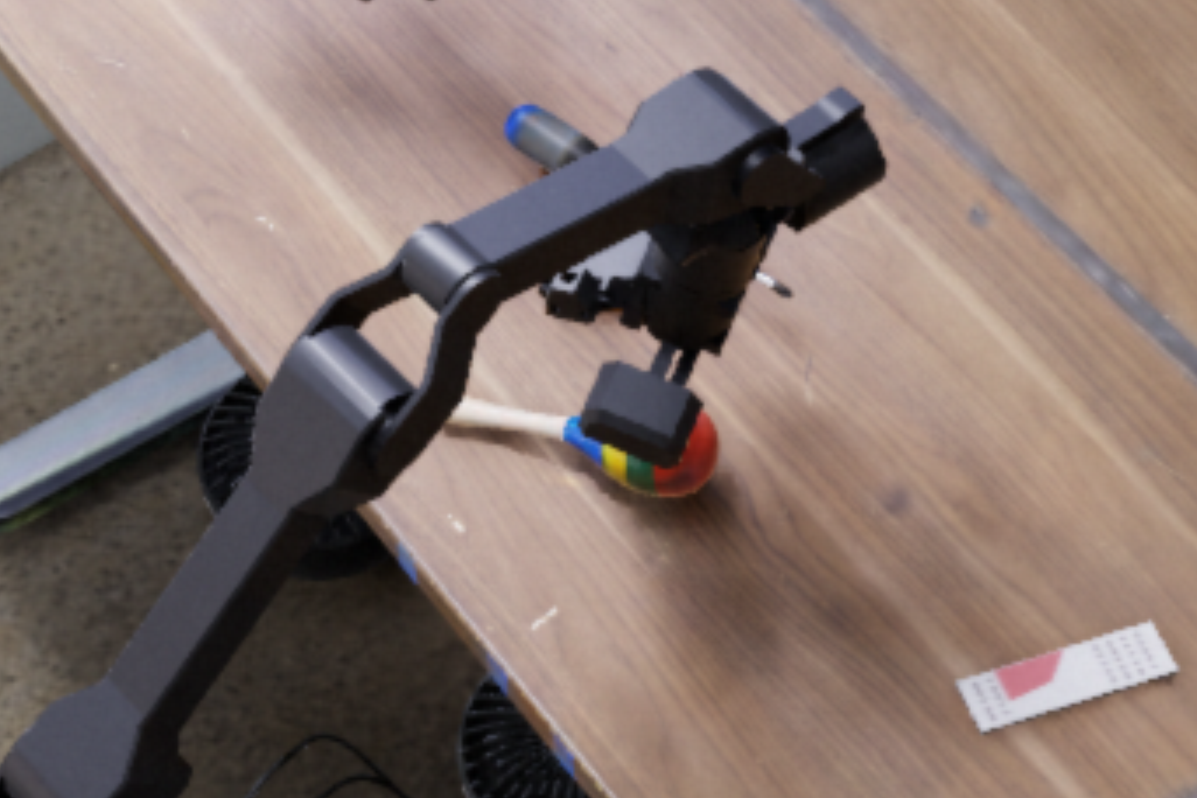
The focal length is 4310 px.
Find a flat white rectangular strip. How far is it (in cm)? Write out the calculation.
Pixel: (1062, 687)
Edge pixels: (966, 709), (1165, 646)
Span in the image = sqrt((1165 - 966)^2 + (709 - 646)^2) = 209 px
Physical span: about 12.5 cm
Depth = focal length * physical span / span in the image = 4310 * 12.5 / 209 = 257.8 cm
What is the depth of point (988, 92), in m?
2.80
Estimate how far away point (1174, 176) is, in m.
2.75
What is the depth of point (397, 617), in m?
3.61
